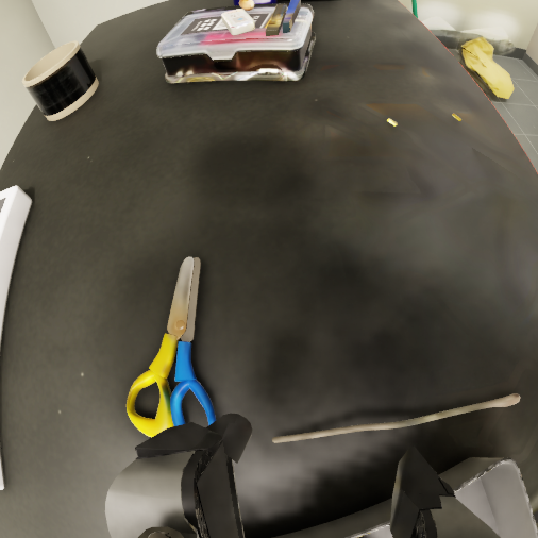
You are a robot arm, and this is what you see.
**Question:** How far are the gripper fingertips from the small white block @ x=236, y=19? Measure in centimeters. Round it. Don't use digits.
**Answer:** thirty-five centimetres

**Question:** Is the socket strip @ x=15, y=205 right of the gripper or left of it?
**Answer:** left

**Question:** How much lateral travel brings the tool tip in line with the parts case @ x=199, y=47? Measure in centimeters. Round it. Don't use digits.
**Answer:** eleven centimetres left

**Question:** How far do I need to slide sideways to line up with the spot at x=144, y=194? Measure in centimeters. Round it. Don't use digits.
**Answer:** fourteen centimetres left

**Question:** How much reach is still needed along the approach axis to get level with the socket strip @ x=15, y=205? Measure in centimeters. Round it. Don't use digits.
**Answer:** twelve centimetres

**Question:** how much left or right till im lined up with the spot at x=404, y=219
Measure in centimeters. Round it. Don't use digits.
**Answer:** six centimetres right

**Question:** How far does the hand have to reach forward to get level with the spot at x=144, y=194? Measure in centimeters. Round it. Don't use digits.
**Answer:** fourteen centimetres

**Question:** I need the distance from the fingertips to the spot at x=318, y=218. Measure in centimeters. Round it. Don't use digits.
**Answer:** sixteen centimetres

